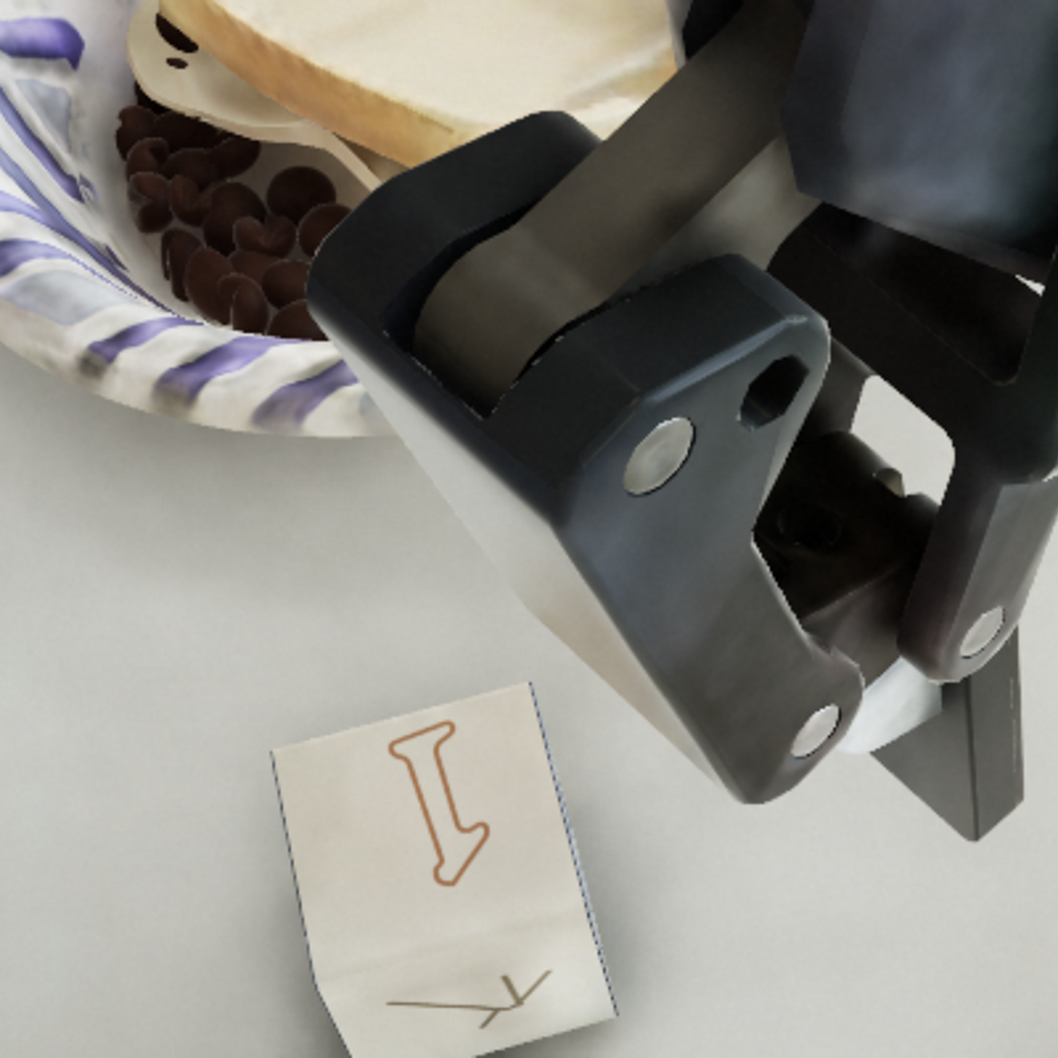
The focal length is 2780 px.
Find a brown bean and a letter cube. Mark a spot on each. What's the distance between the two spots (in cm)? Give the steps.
Brown bean: pixel (202, 260), depth: about 37.7 cm
Letter cube: pixel (374, 829), depth: about 30.6 cm
Difference in the image plane: about 7.8 cm
Depth difference = 37.7 - 30.6 = 7.1 cm
Total distance = sqrt(difference in the image plane^2 + depth difference^2) = sqrt(7.8^2 + 7.1^2) = 10.5 cm
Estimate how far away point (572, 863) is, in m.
0.302
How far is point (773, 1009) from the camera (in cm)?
32.5
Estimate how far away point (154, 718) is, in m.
0.351
